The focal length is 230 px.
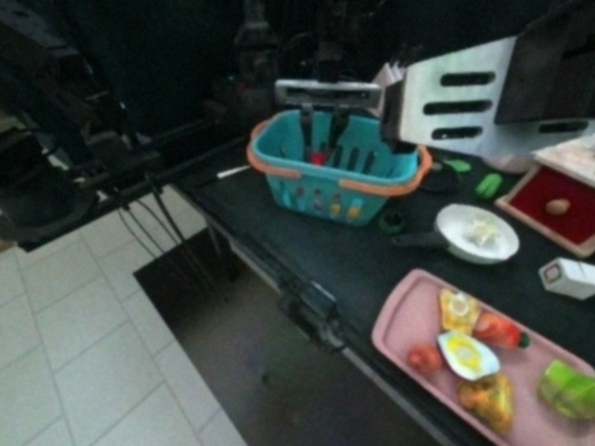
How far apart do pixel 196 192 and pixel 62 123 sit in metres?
0.326

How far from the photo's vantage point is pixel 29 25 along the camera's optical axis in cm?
22.3

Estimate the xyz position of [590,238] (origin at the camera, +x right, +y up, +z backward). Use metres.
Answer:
(0.455, -0.027, -0.398)

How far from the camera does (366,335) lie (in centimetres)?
30.6

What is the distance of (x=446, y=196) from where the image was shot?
50.5 centimetres

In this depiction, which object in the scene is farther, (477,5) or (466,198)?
(477,5)

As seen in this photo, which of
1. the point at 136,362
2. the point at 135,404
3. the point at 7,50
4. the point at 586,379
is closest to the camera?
the point at 7,50

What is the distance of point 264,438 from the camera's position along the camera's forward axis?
75.8cm

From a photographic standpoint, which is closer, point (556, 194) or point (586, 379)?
point (586, 379)

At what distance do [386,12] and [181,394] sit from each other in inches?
57.81

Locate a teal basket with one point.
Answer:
(266, 140)

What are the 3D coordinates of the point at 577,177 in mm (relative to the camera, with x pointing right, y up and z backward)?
(415, 66, -383)

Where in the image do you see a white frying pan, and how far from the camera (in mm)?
(502, 249), 404 mm

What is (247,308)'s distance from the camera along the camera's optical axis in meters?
1.065

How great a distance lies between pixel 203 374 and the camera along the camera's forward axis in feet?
2.859

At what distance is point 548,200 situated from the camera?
426mm

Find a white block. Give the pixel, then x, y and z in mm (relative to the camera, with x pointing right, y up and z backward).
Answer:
[553,275], at (366, -77, -360)

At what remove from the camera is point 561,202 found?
40.0cm

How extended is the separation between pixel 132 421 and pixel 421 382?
41.29 inches

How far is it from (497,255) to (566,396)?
202mm
